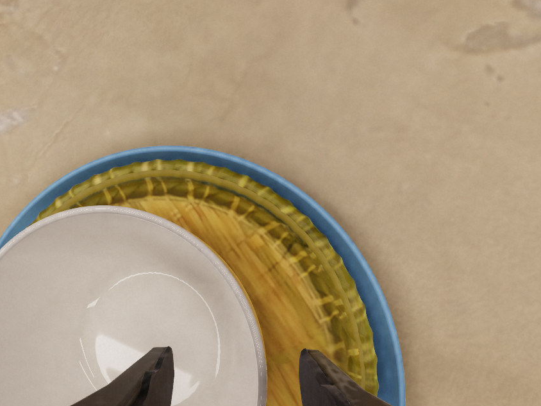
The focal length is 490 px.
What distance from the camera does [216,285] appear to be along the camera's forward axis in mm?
206

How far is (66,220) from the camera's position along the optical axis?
170mm

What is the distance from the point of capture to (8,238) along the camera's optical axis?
0.722 feet

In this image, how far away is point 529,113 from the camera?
22.5cm

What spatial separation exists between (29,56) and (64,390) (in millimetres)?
175

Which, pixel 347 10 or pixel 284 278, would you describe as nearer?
pixel 284 278

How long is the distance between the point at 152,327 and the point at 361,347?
8.9cm

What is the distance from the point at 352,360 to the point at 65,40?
215mm

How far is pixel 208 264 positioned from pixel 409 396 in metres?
0.11

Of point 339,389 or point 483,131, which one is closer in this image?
point 339,389

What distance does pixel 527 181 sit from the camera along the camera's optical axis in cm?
22.3

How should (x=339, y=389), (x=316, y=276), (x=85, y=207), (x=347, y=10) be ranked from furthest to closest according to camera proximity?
1. (x=347, y=10)
2. (x=316, y=276)
3. (x=85, y=207)
4. (x=339, y=389)

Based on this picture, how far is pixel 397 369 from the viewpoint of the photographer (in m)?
0.20

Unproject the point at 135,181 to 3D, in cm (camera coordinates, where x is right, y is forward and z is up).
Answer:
(-6.1, 21.5, 0.9)

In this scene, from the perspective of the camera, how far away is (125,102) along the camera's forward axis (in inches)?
9.77

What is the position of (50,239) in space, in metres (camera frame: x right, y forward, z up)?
(-0.084, 0.181, -0.014)

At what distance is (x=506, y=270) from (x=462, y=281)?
0.73 inches

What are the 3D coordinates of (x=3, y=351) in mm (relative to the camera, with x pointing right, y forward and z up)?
(-107, 188, -60)

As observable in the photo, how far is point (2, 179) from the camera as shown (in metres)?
0.25

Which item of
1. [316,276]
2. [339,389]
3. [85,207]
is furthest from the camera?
[316,276]

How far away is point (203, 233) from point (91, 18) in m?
0.14

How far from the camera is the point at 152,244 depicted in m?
0.21
